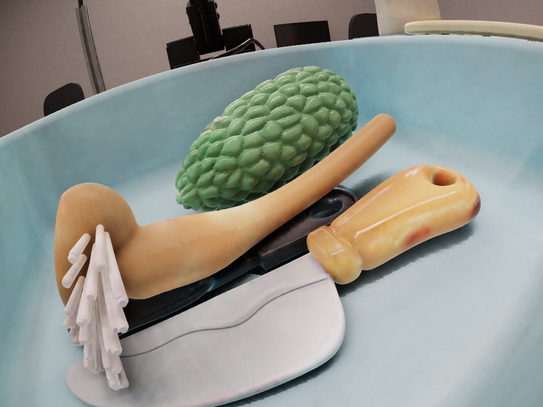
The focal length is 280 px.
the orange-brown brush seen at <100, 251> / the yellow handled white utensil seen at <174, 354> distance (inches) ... 1.1
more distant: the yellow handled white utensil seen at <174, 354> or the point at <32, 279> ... point at <32, 279>
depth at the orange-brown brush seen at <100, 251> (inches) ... 1.5
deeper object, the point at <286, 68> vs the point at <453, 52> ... point at <286, 68>
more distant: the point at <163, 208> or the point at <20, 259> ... point at <163, 208>
